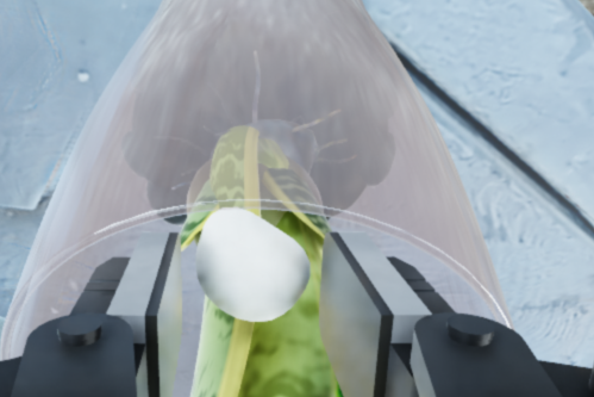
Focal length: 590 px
(1) The white pebble — how wide is it in reality?
Solution: Approximately 0.9in
